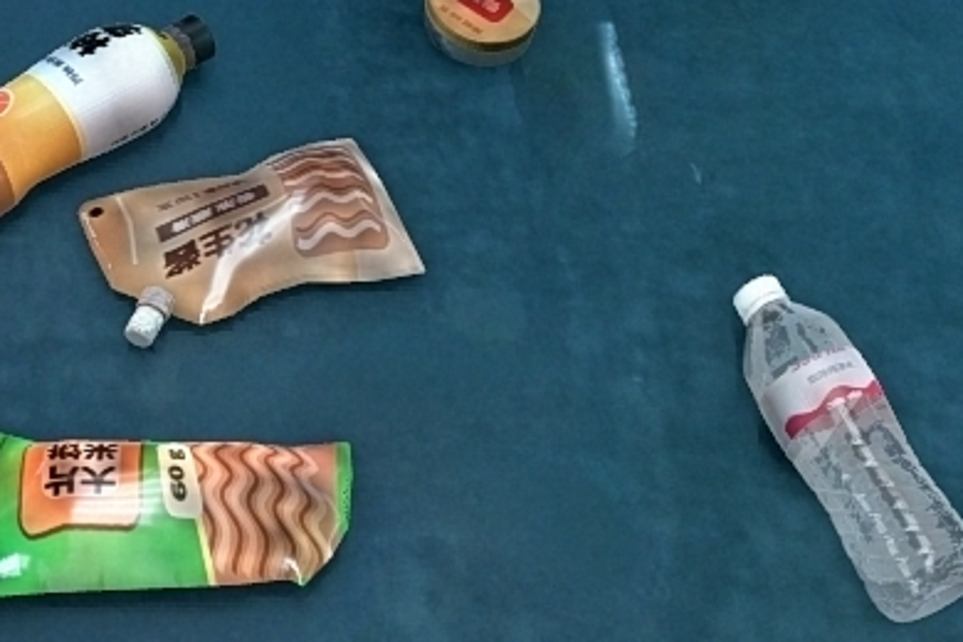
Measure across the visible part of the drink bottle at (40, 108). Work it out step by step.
True span: about 5.9 cm
Opposite edges: (22, 74), (71, 167)
Span in pixels = sqrt((71 - 22)^2 + (167 - 74)^2) = 105 px
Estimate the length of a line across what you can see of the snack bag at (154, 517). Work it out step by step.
True span: about 7.7 cm
Opposite edges: (152, 587), (157, 442)
Span in pixels = sqrt((157 - 152)^2 + (587 - 442)^2) = 145 px
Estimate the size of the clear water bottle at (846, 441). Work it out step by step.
True span: about 20.6 cm
Opposite edges: (766, 304), (944, 606)
Span in pixels = sqrt((944 - 766)^2 + (606 - 304)^2) = 351 px
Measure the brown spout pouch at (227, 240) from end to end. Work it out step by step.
True span: about 17.6 cm
Opposite edges: (104, 269), (391, 202)
Span in pixels = sqrt((391 - 104)^2 + (269 - 202)^2) = 295 px
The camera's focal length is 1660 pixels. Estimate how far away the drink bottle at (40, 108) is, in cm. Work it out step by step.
Depth = focal length * true span / span in pixels = 1660 * 5.9 / 105 = 93.3 cm
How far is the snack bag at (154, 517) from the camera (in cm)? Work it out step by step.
Depth = focal length * true span / span in pixels = 1660 * 7.7 / 145 = 88.2 cm
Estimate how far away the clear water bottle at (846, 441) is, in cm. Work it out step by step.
Depth = focal length * true span / span in pixels = 1660 * 20.6 / 351 = 97.4 cm
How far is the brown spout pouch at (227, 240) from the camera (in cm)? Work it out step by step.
Depth = focal length * true span / span in pixels = 1660 * 17.6 / 295 = 99.0 cm
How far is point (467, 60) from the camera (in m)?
1.11
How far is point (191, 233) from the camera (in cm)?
97.4
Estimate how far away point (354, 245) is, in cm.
99.3
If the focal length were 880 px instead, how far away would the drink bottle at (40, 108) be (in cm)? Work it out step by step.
Depth = focal length * true span / span in pixels = 880 * 5.9 / 105 = 49.4 cm
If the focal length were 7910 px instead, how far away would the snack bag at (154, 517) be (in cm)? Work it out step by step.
Depth = focal length * true span / span in pixels = 7910 * 7.7 / 145 = 420.0 cm
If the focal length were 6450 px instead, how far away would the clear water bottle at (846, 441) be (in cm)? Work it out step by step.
Depth = focal length * true span / span in pixels = 6450 * 20.6 / 351 = 378.5 cm
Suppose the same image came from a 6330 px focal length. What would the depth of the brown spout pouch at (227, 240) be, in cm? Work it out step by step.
Depth = focal length * true span / span in pixels = 6330 * 17.6 / 295 = 377.7 cm
